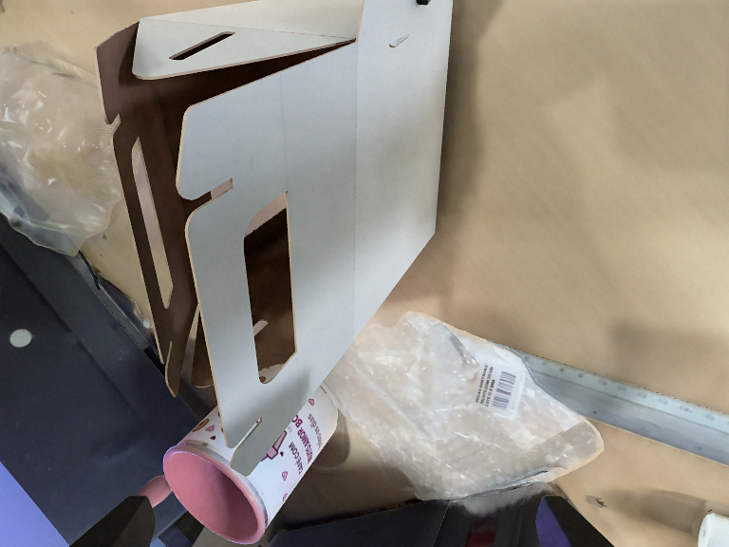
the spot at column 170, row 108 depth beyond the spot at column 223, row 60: 5.8 centimeters.
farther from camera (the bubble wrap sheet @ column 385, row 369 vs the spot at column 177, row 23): The bubble wrap sheet @ column 385, row 369.
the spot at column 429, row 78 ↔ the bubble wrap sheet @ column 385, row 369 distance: 19.4 centimeters.
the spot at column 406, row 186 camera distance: 21.6 centimeters.
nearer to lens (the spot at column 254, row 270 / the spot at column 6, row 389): The spot at column 254, row 270.
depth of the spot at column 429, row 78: 20.9 centimeters.
